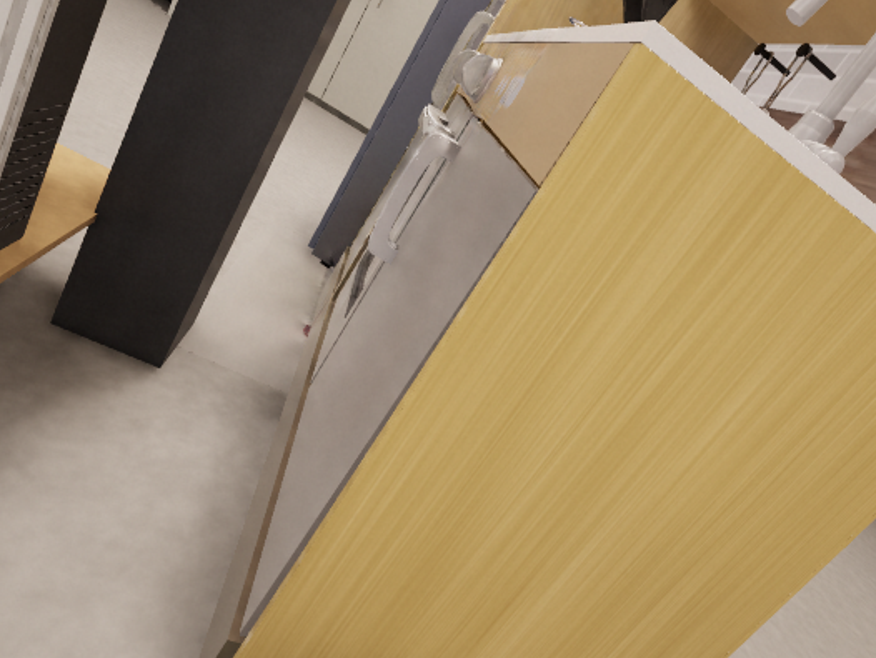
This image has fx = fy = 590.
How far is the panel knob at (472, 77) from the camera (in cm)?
67.2
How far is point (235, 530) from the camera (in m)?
0.67
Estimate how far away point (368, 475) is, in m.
0.39
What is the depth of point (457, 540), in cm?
42.9
